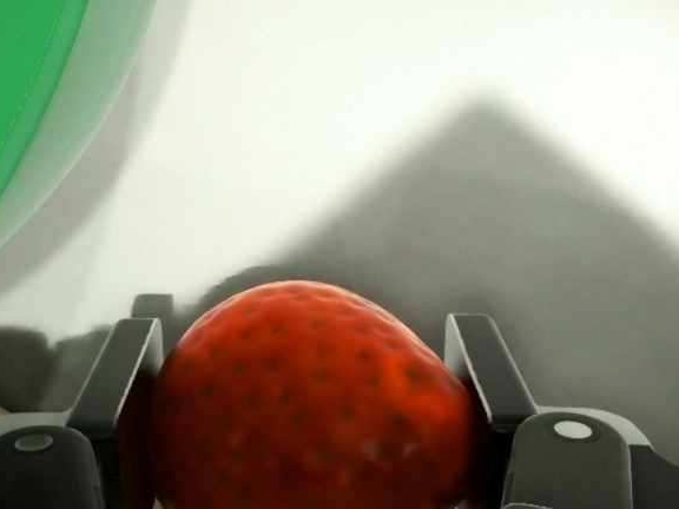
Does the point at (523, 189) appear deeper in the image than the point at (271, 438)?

yes

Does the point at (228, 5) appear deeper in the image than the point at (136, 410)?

yes

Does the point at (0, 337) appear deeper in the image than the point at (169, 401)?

yes

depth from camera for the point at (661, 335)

15.8 centimetres

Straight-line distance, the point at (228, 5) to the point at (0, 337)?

7.3 centimetres

